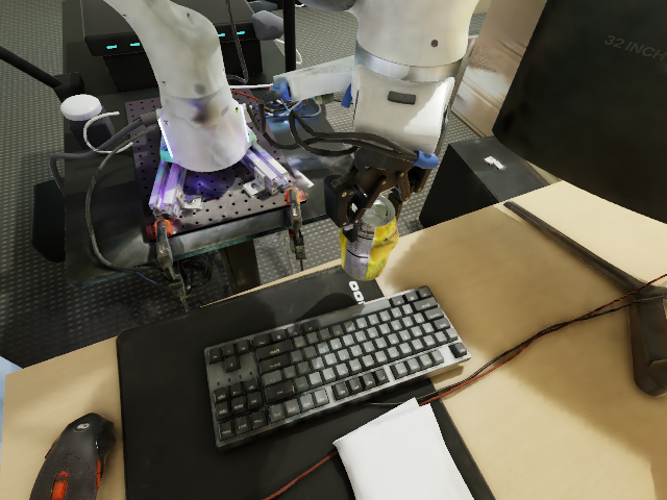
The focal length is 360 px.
[request] How far back from the lens is the spot at (195, 382)?
[reply] Roughly 488 mm.
[request] 200 mm: is the black computer mouse at (64, 460) farther than that from the camera?
[reply] yes
[request] what is distance of the spot at (105, 24) to the camera
[reply] 837 mm.
